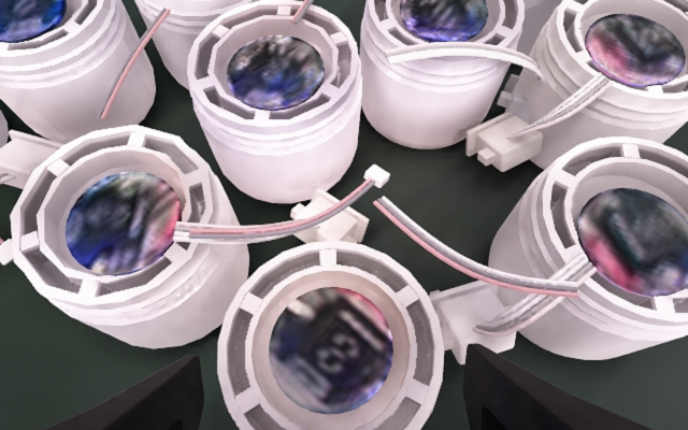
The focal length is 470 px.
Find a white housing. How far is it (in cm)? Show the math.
Pixel: (267, 119)
Edges: (193, 101), (360, 101)
Size in the image = 360 - 193 = 167 px
Real size ≈ 5.1 cm
Depth = focal length · real size / size in the image = 470 · 5.1 / 167 = 14.4 cm
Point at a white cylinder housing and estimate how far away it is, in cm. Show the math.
Pixel: (359, 323)
Edges: (219, 335), (441, 335)
Size in the image = 441 - 219 = 222 px
Real size ≈ 5.0 cm
Depth = focal length · real size / size in the image = 470 · 5.0 / 222 = 10.6 cm
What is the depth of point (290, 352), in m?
0.107
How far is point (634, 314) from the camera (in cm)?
10.9
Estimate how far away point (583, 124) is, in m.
0.150
